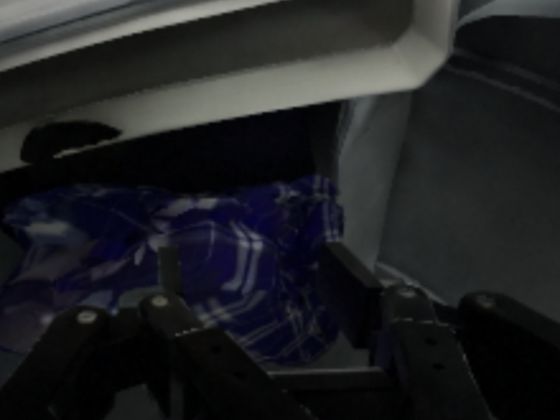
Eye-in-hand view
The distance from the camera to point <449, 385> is 9.0 cm.
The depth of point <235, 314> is 32.2 cm.
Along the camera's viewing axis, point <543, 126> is 37.9 cm out.
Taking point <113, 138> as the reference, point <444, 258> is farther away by 28.8 cm.
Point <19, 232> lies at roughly 28.2 cm from the camera.
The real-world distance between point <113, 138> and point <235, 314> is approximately 14.5 cm.
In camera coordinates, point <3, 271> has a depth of 48.5 cm.
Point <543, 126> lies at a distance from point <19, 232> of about 37.0 cm.
